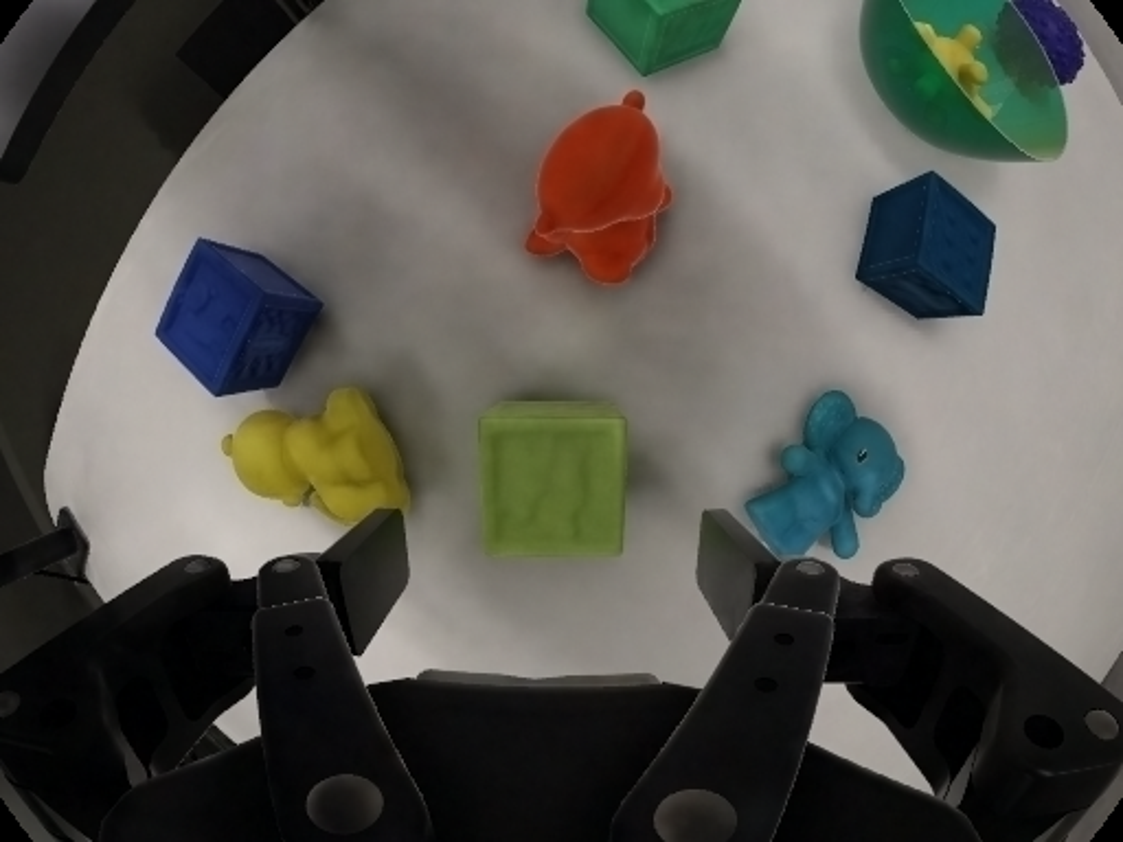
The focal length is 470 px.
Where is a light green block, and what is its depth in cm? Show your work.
Position in the image: (529, 511)
Endpoints: (480, 479), (625, 479)
Size in pixels = 625 - 480 = 145 px
Physical size ~ 5.3 cm
Depth = focal length * physical size / size in pixels = 470 * 5.3 / 145 = 17.2 cm
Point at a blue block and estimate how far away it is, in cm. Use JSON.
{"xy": [255, 319], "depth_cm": 16.0}
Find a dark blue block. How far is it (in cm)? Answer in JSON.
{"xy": [920, 242], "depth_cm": 15.5}
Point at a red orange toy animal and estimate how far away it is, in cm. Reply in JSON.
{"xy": [606, 165], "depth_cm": 13.0}
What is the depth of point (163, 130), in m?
0.727
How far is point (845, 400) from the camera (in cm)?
20.7
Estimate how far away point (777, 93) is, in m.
0.194
